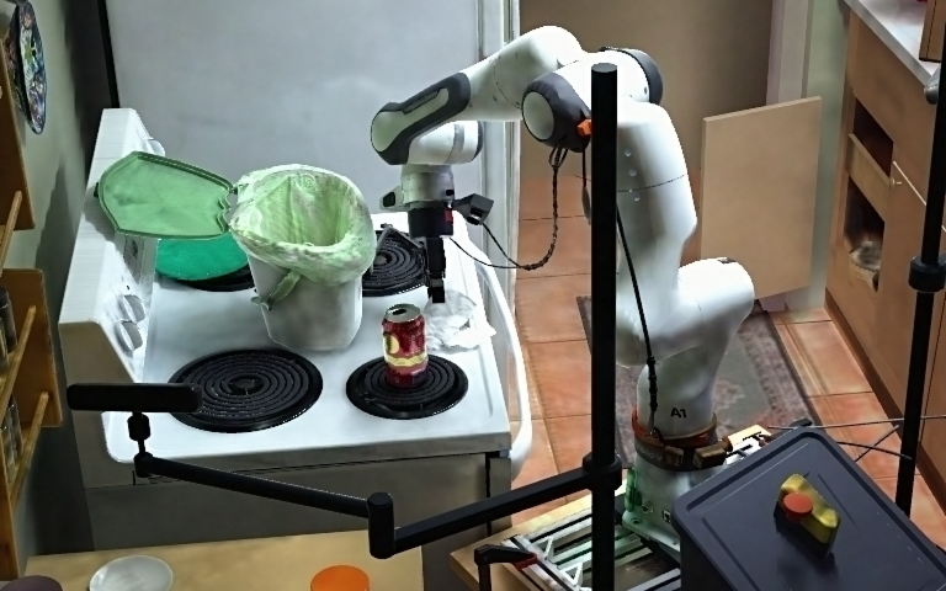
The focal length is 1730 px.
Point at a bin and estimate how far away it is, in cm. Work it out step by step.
Location: (302, 301)
Edges: (163, 156), (362, 295)
Size in pixels = √((362 - 163)² + (295 - 156)²) = 243 px
Real size ≈ 41.5 cm
Distance = focal length × real size / size in pixels = 1730 × 41.5 / 243 = 295.5 cm
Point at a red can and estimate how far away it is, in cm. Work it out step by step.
Location: (397, 319)
Edges: (401, 304), (409, 387)
Size in pixels = √((409 - 401)² + (387 - 304)²) = 83 px
Real size ≈ 12.9 cm
Distance = focal length × real size / size in pixels = 1730 × 12.9 / 83 = 268.9 cm
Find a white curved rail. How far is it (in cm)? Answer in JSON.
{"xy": [505, 473], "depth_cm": 261.9}
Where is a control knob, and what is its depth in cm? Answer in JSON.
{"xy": [129, 339], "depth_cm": 249.4}
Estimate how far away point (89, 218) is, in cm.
269.3
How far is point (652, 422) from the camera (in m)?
2.385
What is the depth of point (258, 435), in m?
2.597
